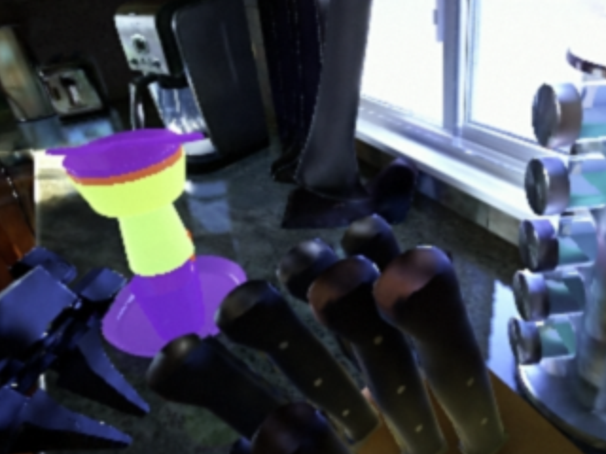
deeper of the black-handled knife at x=267, y=331 and point x=438, y=275: black-handled knife at x=267, y=331
deeper of the coffee maker at x=216, y=72 and point x=29, y=290: coffee maker at x=216, y=72
deeper of point x=99, y=286 and point x=341, y=173: point x=341, y=173
deeper of the dark curtain at x=305, y=8 and point x=404, y=422: dark curtain at x=305, y=8
estimated depth of point x=580, y=350 (centimetres): 37
point x=516, y=326 depth (centimetres): 40
